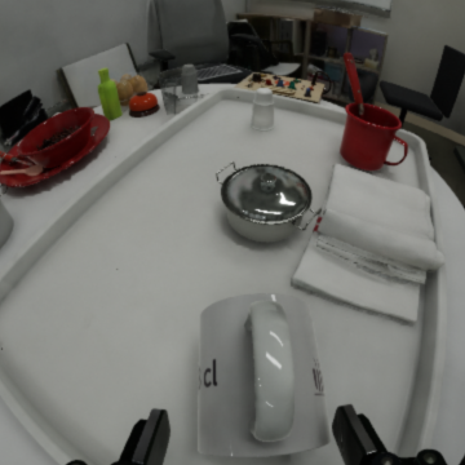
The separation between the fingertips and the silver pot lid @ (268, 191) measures 20 cm.
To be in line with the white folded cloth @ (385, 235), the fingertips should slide 14 cm to the right.
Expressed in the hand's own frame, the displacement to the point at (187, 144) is 9 cm to the left, 20 cm up and 33 cm forward.
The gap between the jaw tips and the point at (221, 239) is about 19 cm.
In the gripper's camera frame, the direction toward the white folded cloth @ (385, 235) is up.
